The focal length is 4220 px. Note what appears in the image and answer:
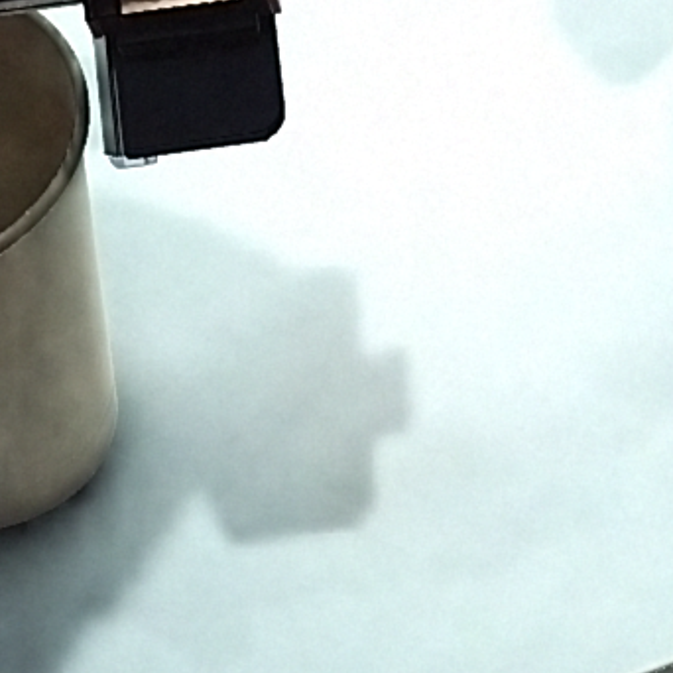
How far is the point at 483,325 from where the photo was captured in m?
0.848

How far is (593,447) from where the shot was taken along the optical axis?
82.6 centimetres

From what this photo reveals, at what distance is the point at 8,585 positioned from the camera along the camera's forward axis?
0.825m

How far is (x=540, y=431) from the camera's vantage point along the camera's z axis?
0.830 metres

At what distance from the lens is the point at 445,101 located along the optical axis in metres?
0.885

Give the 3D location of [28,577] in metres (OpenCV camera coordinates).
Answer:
(-0.060, 0.047, 0.826)

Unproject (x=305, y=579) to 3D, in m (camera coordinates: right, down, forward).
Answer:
(-0.006, 0.047, 0.817)

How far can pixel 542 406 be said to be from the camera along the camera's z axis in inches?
32.84

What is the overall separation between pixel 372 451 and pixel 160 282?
0.210 ft

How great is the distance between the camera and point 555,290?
2.792ft

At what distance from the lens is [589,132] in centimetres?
87.5

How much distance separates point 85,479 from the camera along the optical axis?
2.741ft

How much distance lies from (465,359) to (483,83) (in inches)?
2.84

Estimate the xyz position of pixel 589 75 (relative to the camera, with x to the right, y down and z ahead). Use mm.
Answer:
(53, -55, 884)
